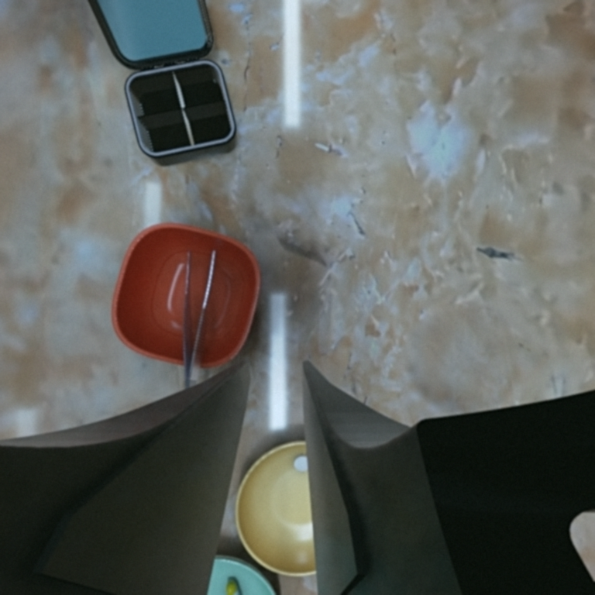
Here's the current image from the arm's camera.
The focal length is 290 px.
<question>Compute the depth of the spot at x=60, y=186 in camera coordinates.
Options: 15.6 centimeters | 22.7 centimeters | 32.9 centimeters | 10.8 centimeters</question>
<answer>22.7 centimeters</answer>
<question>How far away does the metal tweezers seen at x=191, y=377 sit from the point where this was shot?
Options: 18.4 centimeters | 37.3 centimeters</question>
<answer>18.4 centimeters</answer>
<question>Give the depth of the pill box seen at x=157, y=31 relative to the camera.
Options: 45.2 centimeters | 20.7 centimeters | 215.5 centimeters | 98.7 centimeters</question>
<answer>20.7 centimeters</answer>
